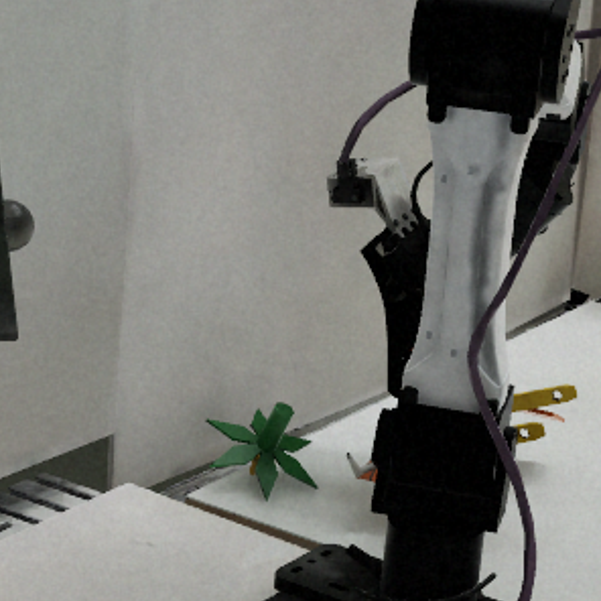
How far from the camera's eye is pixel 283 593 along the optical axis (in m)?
1.500

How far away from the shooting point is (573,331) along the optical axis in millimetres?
2137

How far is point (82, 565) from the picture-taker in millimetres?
1548

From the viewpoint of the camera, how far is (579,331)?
7.015 feet

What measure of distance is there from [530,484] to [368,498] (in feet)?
0.453

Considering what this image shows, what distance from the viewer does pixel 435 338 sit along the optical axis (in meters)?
1.421

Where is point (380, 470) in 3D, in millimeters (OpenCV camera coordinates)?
(51, 108, 1454)

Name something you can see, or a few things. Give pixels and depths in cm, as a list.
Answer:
- palm crown (271, 441): 171.1 cm
- yellow bars (532, 407): 174.8 cm

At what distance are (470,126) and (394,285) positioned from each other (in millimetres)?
327

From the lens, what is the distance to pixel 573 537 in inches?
66.07

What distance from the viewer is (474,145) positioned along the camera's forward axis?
1.374 metres

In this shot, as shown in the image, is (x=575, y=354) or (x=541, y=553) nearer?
(x=541, y=553)

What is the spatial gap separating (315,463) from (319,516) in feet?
0.336

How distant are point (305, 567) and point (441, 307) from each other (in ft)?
0.721

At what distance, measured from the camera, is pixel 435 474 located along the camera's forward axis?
1.445m

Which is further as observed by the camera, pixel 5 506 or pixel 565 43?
pixel 5 506

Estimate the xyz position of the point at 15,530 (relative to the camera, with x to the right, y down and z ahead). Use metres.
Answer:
(-0.199, 0.161, 1.603)
